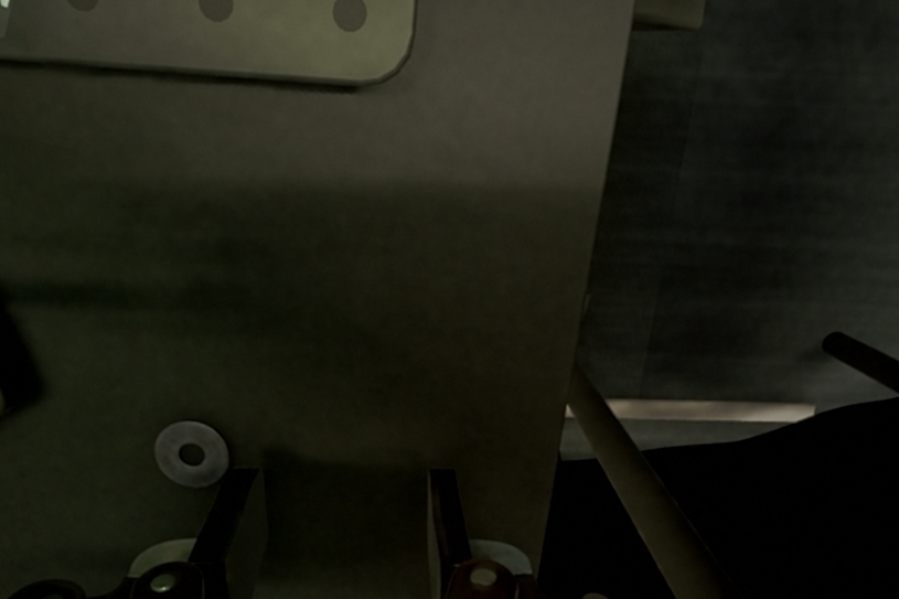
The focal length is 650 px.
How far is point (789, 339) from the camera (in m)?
1.040
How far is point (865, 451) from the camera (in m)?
0.898
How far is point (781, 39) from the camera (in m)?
0.887
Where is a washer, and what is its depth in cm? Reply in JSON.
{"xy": [188, 429], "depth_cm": 16.7}
